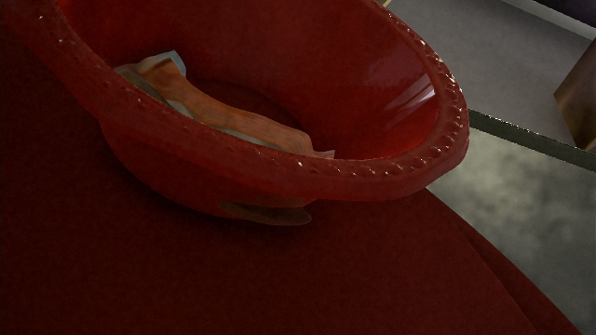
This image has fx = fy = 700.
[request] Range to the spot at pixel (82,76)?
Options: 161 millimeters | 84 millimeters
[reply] 161 millimeters
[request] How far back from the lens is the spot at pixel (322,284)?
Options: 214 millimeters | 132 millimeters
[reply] 214 millimeters
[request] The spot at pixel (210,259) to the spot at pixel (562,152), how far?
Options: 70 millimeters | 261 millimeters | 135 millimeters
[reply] 261 millimeters
